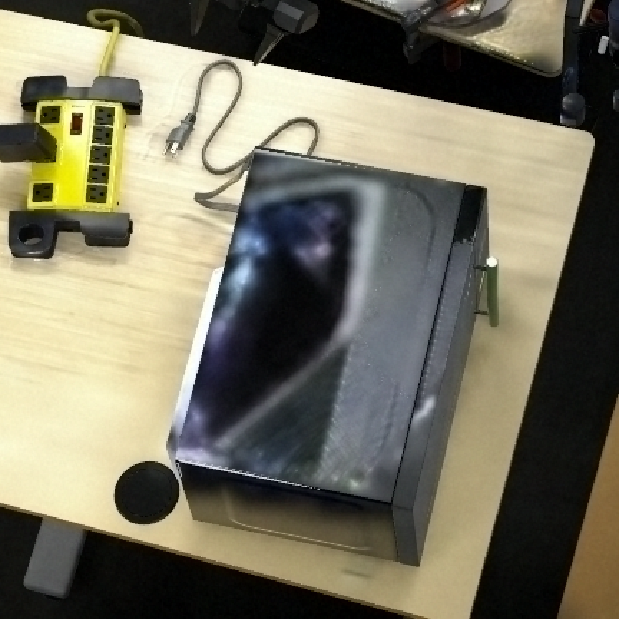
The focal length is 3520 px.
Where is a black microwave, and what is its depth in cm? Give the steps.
Position in the image: (284, 450)
Edge pixels: (290, 540), (389, 169)
Apparent size = √((389 − 290)² + (540 − 169)²) = 384 px
True size ≈ 48.4 cm
Distance from the camera = focal length × true size ÷ apparent size = 3520 × 48.4 ÷ 384 = 443.7 cm
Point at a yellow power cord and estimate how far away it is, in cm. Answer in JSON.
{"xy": [101, 25], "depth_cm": 483.7}
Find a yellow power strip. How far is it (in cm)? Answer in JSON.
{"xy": [58, 198], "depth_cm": 468.6}
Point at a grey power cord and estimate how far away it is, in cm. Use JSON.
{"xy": [244, 168], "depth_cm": 445.9}
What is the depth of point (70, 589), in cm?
543.2
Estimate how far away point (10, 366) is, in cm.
465.5
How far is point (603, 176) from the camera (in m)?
5.554
